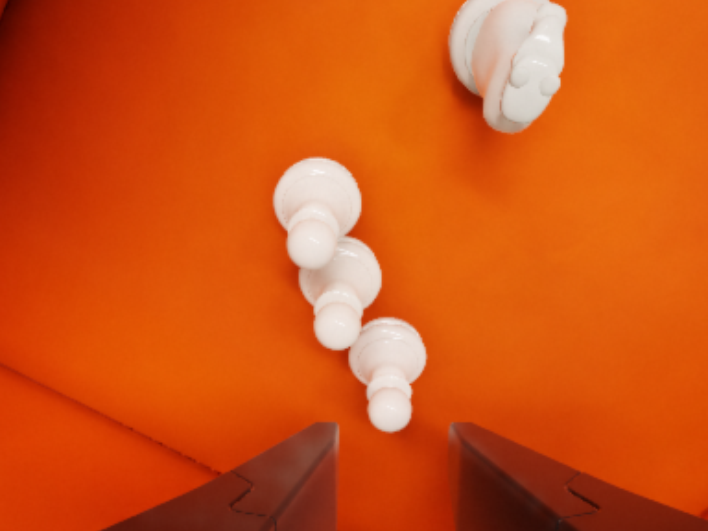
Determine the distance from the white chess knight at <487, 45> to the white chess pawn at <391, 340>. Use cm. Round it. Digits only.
6

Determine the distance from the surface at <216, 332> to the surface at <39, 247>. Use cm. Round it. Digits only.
4

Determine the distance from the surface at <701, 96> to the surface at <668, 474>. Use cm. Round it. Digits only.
9

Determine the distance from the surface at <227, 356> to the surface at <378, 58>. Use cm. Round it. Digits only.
7

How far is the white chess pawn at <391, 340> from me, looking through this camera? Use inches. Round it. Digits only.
6

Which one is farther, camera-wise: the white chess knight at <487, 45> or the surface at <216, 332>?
surface at <216, 332>

